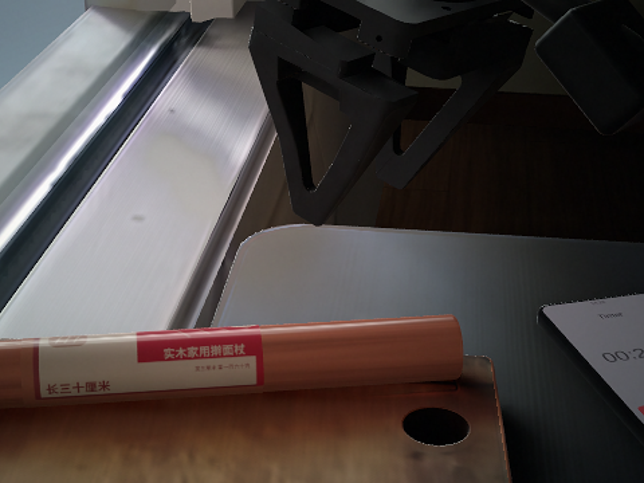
Operator: How far away from the viewer does the wooden rolling pin @ column 132, row 360 sit? (in inches)
Robot: About 22.2 in.
Operator: Report the depth value at point column 592, row 459. (in inches)
Robot: About 23.1 in.
Operator: What's the extra depth of the smartphone @ column 616, row 336 beyond point column 239, row 440? (in inches)
Robot: About 4.6 in.
Operator: Tell me which of point column 405, row 250 and point column 513, row 431 is more distant from the lens.
Robot: Point column 405, row 250.
Operator: Estimate how far from the lens point column 353, row 44 is. (in inches)
Robot: About 18.3 in.
Operator: From the camera, how far is point column 137, row 146? (in inches)
Robot: About 37.5 in.
Operator: Guess how far point column 336, row 184 is from the lens. (in inches)
Robot: About 19.1 in.
